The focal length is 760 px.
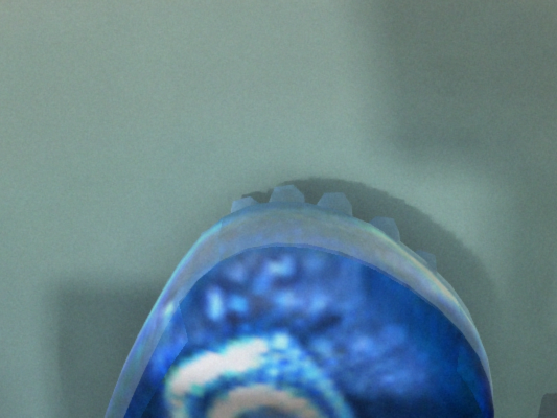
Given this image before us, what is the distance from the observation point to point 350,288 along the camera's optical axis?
0.091 m

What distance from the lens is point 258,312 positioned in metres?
0.091

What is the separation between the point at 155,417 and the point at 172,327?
0.041 feet

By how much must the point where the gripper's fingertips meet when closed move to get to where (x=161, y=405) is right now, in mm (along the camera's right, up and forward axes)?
(-13, 6, -17)

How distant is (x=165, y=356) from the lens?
96 mm

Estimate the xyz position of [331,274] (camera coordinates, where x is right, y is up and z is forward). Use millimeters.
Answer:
(6, -8, 92)

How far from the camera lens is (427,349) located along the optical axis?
0.093 metres

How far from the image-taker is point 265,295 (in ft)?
0.298

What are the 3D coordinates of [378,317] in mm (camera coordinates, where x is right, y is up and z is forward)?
(12, -13, 92)

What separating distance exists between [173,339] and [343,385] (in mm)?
22

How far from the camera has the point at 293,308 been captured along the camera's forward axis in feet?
0.299

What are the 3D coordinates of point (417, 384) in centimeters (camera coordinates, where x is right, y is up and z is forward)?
(1.7, -2.2, 9.4)

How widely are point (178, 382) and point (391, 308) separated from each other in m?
0.029

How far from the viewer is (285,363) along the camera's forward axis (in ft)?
0.305

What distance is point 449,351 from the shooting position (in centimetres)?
9.5

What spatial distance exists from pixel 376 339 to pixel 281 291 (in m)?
0.013

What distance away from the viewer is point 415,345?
0.093 metres

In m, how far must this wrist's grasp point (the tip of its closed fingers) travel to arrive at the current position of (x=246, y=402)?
0.020
